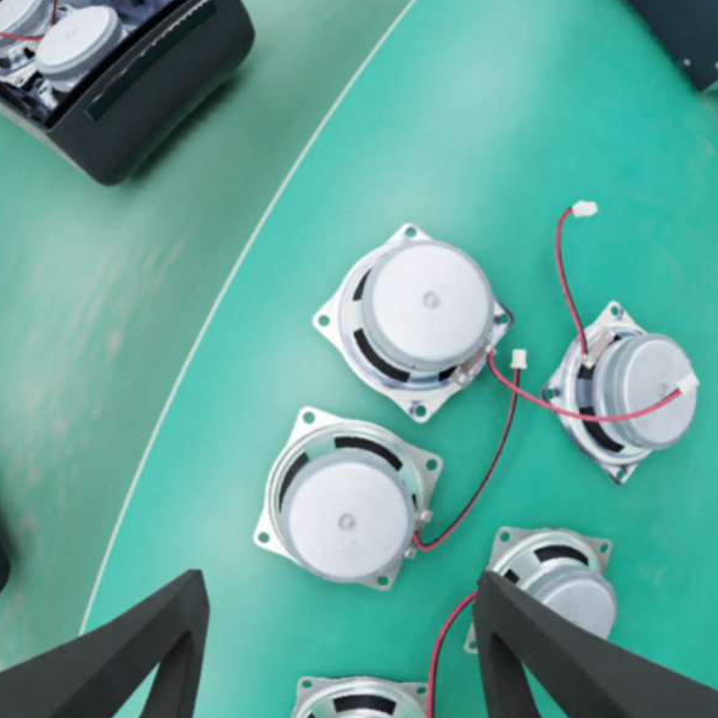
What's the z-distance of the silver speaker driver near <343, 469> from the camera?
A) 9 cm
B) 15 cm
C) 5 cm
B) 15 cm
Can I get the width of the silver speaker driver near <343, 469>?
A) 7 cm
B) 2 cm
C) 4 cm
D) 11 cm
A) 7 cm
